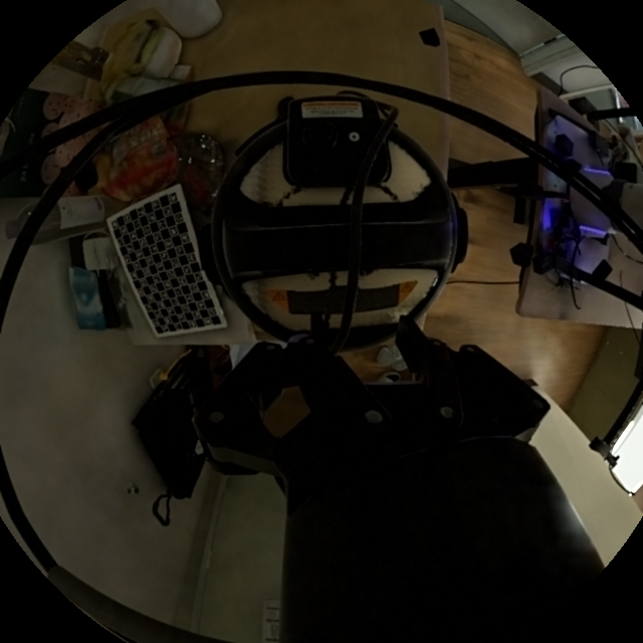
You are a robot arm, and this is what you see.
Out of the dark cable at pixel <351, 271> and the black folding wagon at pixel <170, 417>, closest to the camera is the dark cable.
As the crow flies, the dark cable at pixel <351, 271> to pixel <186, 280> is 0.414 metres.
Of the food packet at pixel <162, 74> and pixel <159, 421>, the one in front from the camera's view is the food packet at pixel <162, 74>.
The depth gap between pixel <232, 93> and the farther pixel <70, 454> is 0.061 metres.
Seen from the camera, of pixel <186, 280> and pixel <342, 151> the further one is pixel <186, 280>.
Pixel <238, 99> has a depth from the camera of 0.350 metres.
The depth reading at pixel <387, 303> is 0.246 metres.
